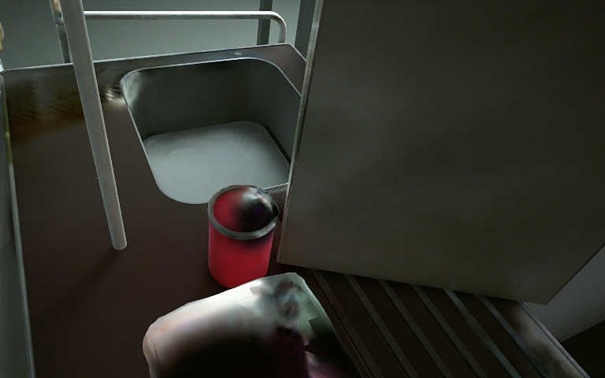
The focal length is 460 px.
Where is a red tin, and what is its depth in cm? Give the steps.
Pixel: (231, 245)
Opposite edges: (208, 237), (273, 234)
Size in pixels = sqrt((273 - 208)^2 + (237 - 234)^2) = 65 px
Real size ≈ 7.8 cm
Distance = focal length * real size / size in pixels = 460 * 7.8 / 65 = 55.2 cm
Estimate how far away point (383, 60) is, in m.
0.401
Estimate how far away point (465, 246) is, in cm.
56.3
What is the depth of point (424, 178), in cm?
49.2
